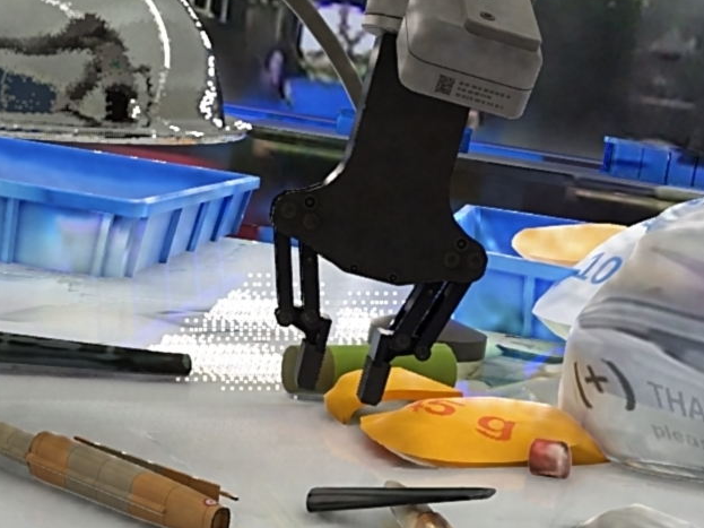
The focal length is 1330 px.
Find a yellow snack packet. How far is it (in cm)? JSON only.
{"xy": [470, 426], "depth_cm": 69.8}
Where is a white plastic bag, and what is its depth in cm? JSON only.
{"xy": [665, 382], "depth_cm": 73.4}
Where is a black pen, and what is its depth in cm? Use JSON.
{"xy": [361, 501], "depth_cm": 56.2}
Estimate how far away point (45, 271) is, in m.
1.091
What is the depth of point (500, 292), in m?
1.114
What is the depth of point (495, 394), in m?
0.878
